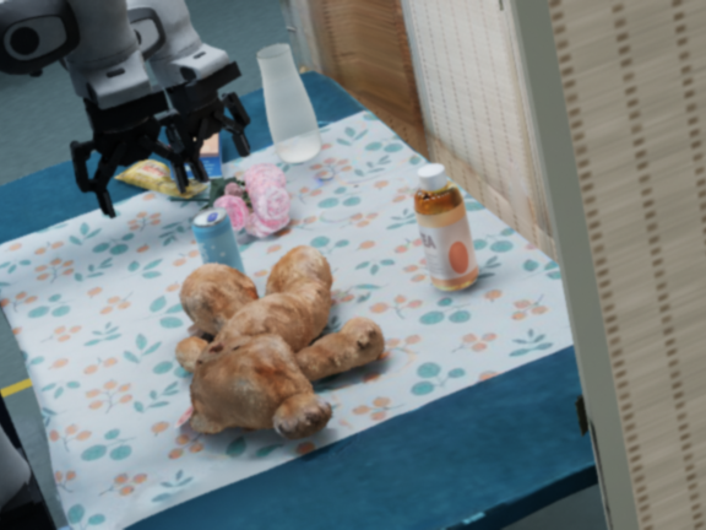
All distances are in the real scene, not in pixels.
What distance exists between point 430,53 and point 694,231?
5.063 feet

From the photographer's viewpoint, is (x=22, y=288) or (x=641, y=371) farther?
(x=22, y=288)

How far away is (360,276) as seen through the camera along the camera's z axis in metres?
2.215

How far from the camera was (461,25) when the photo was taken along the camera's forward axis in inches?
109.11

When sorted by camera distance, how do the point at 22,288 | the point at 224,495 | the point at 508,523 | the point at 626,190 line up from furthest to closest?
1. the point at 22,288
2. the point at 224,495
3. the point at 508,523
4. the point at 626,190

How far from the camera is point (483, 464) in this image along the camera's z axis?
176.8 centimetres

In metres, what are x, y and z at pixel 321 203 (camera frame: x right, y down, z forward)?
(-0.050, -0.099, 2.452)

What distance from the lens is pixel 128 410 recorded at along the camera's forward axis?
2.045 meters

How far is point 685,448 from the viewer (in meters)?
1.688

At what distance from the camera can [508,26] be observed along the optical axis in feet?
8.226

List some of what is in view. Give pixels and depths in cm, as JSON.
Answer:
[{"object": "brown tea bottle", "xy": [447, 265], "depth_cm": 209.3}, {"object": "brown teddy bear", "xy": [277, 360], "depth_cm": 188.9}, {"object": "translucent glass container", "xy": [293, 141], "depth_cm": 257.9}, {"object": "pink flower bouquet", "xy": [261, 178], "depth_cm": 237.3}]

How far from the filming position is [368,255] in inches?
89.15

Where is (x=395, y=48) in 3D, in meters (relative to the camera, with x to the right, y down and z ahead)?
(0.088, -0.449, 3.177)

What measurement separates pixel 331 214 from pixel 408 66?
34.99 inches

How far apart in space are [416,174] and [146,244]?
0.449 m

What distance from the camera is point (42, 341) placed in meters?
2.266

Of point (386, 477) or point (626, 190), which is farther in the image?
point (386, 477)

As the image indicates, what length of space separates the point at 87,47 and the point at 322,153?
90.4 centimetres
